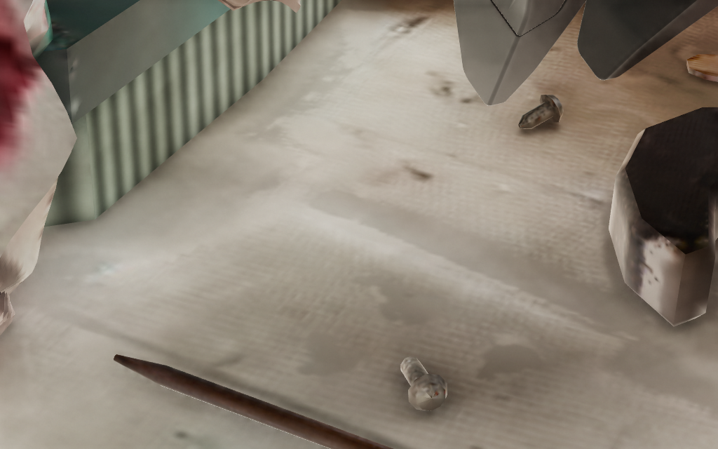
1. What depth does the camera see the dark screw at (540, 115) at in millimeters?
Roughly 393 millimeters.
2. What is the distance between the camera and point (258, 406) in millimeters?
Roughly 281 millimeters.
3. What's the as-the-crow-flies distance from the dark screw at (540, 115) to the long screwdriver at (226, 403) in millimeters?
Roughly 139 millimeters.
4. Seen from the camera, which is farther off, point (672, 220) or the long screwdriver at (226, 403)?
Point (672, 220).
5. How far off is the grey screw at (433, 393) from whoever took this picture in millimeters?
Roughly 300 millimeters.
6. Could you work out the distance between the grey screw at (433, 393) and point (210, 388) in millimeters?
Roughly 41 millimeters.
